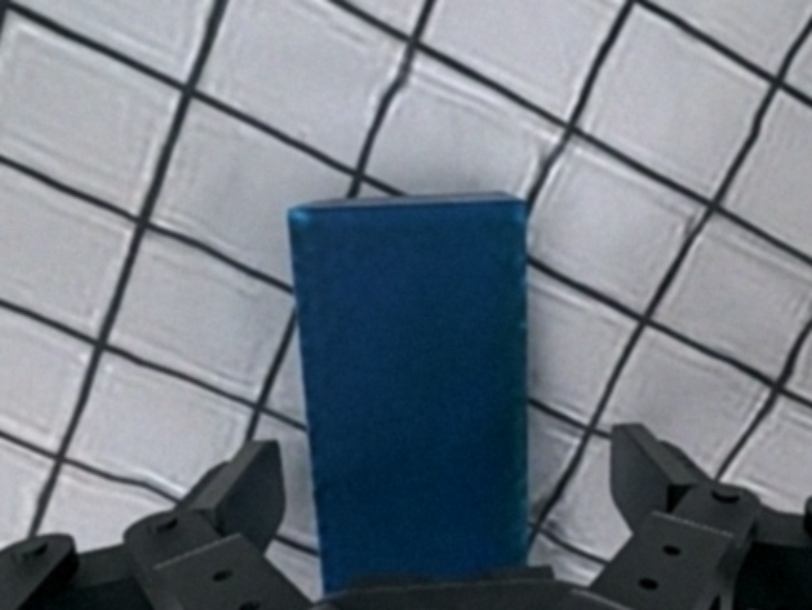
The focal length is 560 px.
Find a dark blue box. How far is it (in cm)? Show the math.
Position in the image: (389, 304)
Endpoints: (304, 400), (527, 379)
Size in the image = √((527 − 304)² + (400 − 379)²) = 224 px
True size ≈ 5.3 cm
Depth = focal length × true size ÷ size in the image = 560 × 5.3 ÷ 224 = 13.2 cm
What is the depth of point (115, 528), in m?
0.174
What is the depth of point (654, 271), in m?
0.166
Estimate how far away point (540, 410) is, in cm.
17.1
